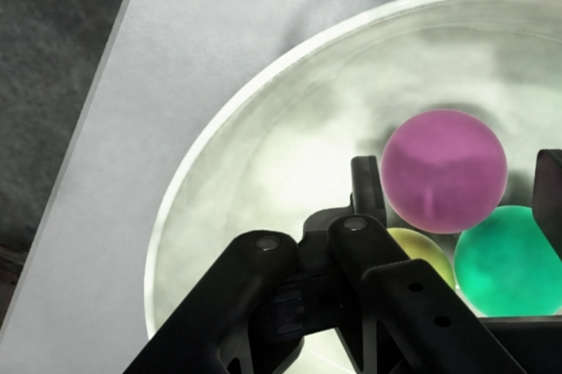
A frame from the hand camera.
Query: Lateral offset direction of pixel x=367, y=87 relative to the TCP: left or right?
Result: left
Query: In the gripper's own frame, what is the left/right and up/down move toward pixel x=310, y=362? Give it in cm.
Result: 4.3 cm left, then 8.1 cm down
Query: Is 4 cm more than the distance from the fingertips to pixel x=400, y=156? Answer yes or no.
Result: yes
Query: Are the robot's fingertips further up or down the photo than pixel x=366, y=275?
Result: up
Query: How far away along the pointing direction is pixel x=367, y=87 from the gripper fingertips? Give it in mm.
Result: 25 mm
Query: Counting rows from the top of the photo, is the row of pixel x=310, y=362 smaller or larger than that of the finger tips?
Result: larger
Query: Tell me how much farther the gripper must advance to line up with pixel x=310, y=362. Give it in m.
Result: 0.013 m
